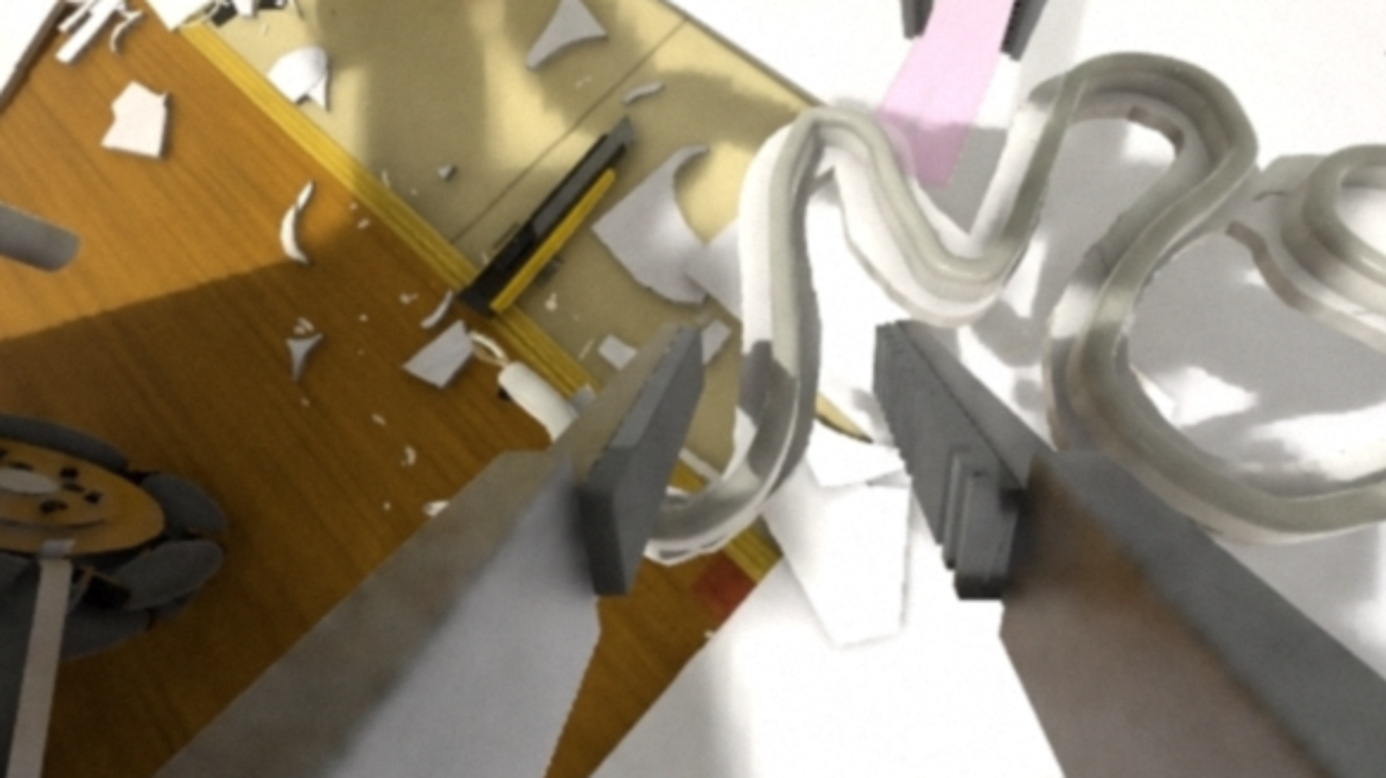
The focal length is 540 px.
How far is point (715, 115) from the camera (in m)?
0.389
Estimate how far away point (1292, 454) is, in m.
0.278
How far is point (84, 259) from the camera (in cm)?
42.5
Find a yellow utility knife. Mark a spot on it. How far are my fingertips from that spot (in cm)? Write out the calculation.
Where the fingertips would meet: pixel (791, 353), depth ≈ 9.8 cm
Yellow utility knife: pixel (568, 205), depth ≈ 36.7 cm
Ahead = object depth - fingertip depth = 36.7 - 9.8 = 26.9 cm
Right of the fingertips ≈ -14.0 cm
Down from the fingertips ≈ -11.7 cm
Distance = √(ahead² + right² + down²) = √(26.9² + (-14.0)² + (-11.7)²) = 32.5 cm
